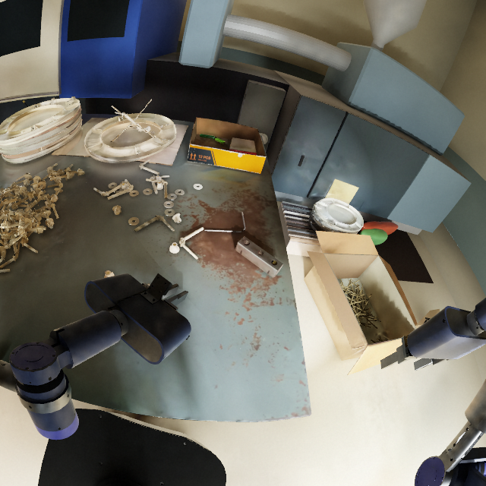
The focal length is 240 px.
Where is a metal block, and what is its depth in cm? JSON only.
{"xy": [251, 253], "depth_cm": 57.4}
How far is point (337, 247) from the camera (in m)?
1.48
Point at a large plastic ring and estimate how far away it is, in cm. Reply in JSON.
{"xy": [56, 115], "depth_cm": 67.3}
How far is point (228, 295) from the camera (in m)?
0.52
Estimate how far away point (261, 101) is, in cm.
166.4
